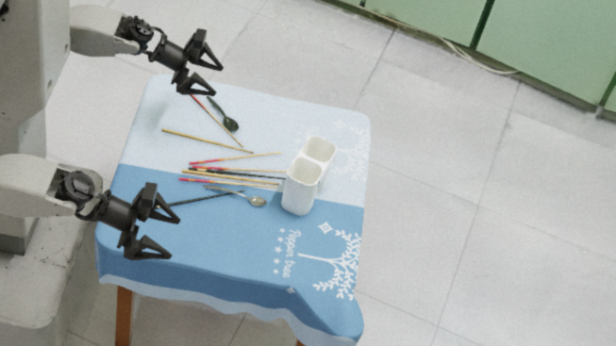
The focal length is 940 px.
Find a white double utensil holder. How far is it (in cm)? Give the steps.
Position in the image: (319, 152)
Edge pixels: (289, 211), (325, 139)
Span in the image = √((325 - 289)² + (211 - 139)²) = 80 px
Actual span ≈ 18.7 cm
Depth = focal length × actual span / span in the image = 940 × 18.7 / 80 = 219.7 cm
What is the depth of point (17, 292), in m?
2.240
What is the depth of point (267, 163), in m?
2.292
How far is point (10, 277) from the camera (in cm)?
226.9
